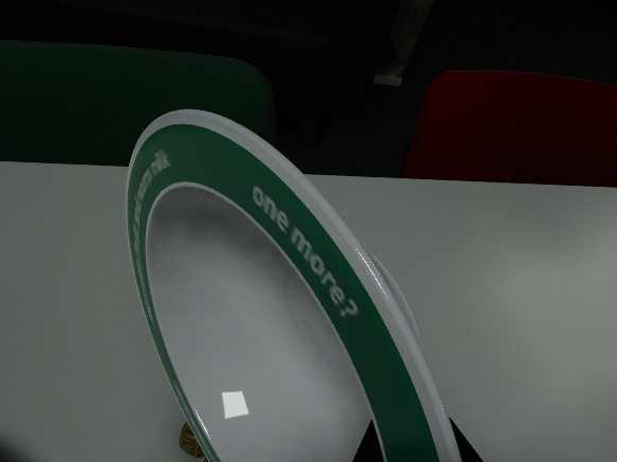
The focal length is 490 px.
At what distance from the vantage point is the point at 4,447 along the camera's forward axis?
0.241 meters

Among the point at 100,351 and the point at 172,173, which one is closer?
the point at 172,173

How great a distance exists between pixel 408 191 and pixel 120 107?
0.277 metres

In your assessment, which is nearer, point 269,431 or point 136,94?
point 269,431

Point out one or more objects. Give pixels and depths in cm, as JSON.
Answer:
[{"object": "white bowl", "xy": [250, 280], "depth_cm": 20.7}]

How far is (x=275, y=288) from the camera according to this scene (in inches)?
8.14

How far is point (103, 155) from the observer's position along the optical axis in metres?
0.493

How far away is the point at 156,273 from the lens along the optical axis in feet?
0.645

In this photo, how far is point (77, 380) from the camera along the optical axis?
0.881ft

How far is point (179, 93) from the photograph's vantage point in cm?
48.2

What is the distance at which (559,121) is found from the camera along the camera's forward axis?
71.7cm

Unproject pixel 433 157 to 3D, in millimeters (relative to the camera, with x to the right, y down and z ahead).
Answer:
(168, -97, 631)

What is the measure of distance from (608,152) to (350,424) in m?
0.769

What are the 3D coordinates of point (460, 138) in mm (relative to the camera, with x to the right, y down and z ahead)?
(209, -127, 649)

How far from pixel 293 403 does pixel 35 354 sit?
15.1 cm

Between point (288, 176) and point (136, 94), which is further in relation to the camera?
point (136, 94)

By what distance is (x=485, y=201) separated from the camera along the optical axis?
460mm

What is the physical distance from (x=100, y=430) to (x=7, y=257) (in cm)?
12.5
